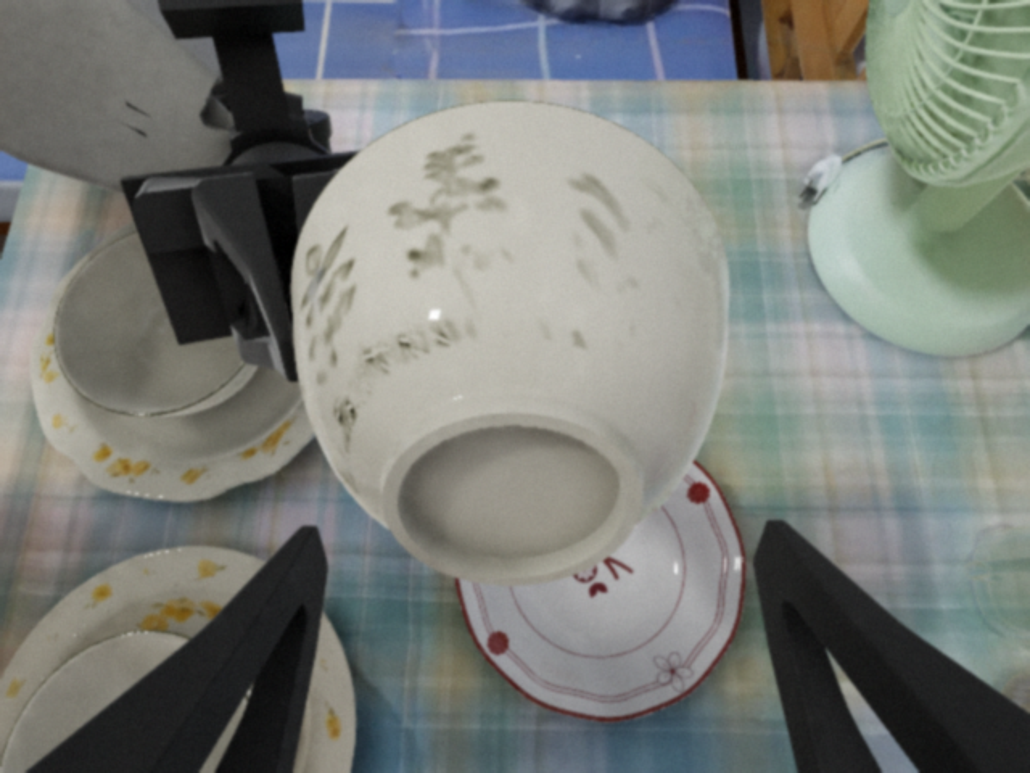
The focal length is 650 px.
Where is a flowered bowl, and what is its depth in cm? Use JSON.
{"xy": [465, 258], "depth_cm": 13.2}
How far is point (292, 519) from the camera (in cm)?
44.9
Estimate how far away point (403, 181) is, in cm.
14.8
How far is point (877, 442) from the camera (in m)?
0.47
